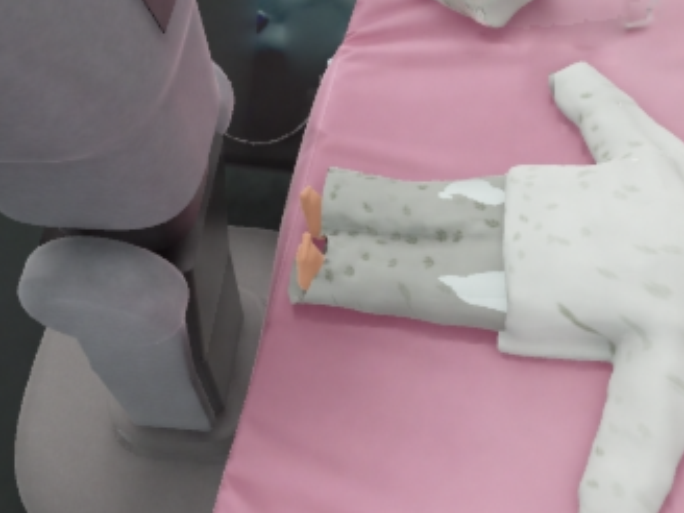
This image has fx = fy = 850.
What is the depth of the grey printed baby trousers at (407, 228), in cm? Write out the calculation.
Real size ≈ 13.4 cm
Edge pixels: (396, 315), (413, 181)
Size in the image = √((413 - 396)² + (315 - 181)²) = 135 px
Depth = focal length × real size / size in the image = 850 × 13.4 / 135 = 84.4 cm
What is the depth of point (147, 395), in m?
1.048
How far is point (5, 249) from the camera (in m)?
1.763
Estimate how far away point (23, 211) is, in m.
0.662
